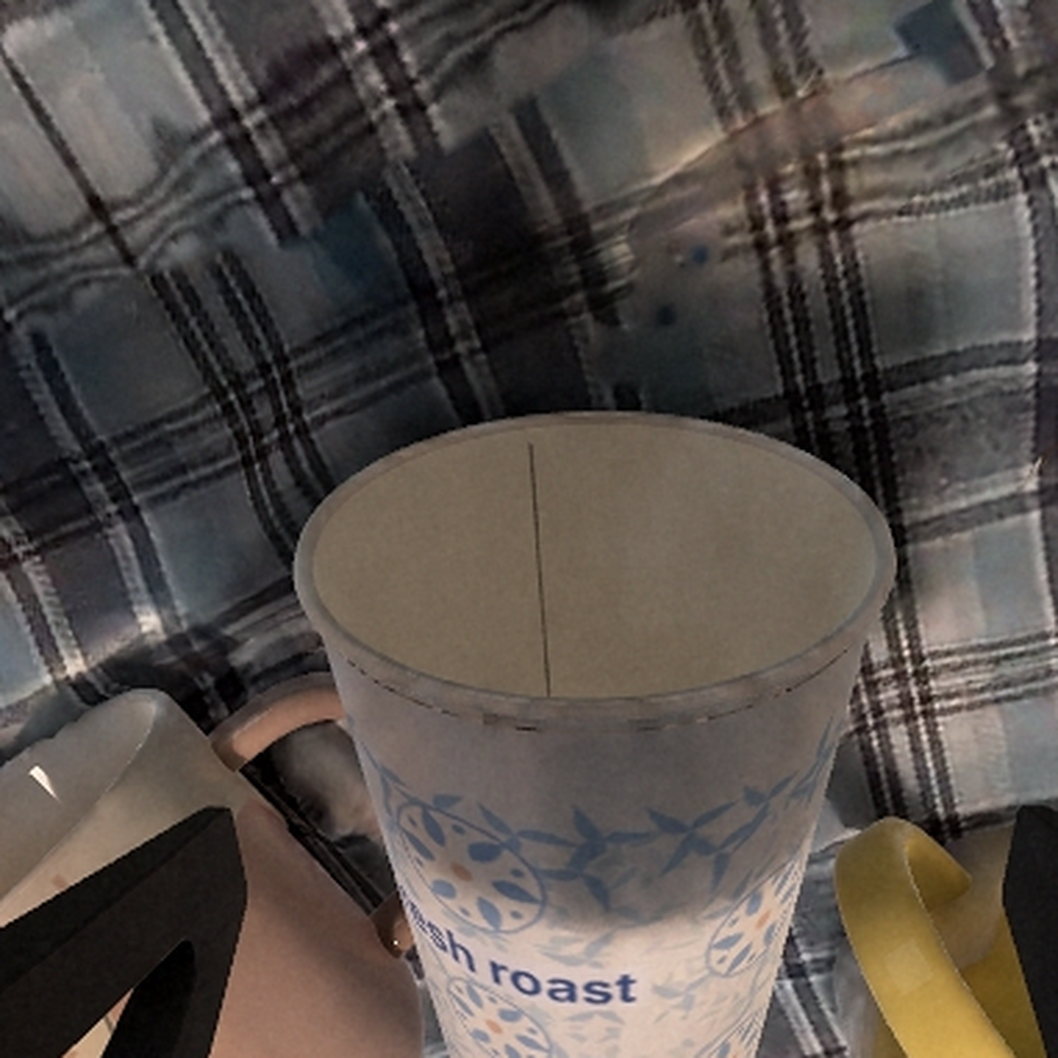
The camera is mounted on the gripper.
Would the white paper cup make it through a 17 cm-wide passage?
A: No
B: Yes
B
Before I go further, how long is the white paper cup?
A: 22.1 cm
B: 12.1 cm
B
Can you tell how far the white paper cup is from the camera?
A: 20.5 cm
B: 4.7 cm
C: 7.6 cm
D: 12.5 cm
A
